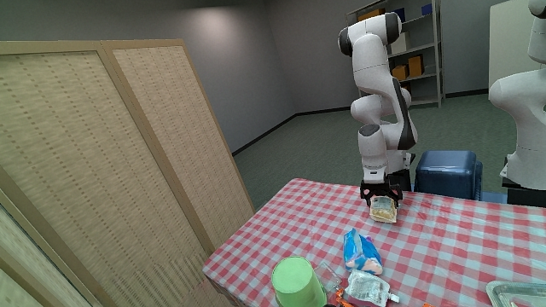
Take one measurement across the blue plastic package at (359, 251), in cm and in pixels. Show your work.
True span ≈ 11.0 cm
Edges: (342, 251), (376, 251)
Span in pixels = 376 - 342 = 34 px
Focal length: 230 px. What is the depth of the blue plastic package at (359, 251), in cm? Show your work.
Depth = focal length × true span / span in pixels = 230 × 11.0 / 34 = 74.4 cm
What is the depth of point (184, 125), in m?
1.22
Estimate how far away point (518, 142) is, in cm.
77.8
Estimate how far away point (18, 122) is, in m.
0.66
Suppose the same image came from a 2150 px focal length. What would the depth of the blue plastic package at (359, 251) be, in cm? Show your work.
Depth = focal length × true span / span in pixels = 2150 × 11.0 / 34 = 695.6 cm
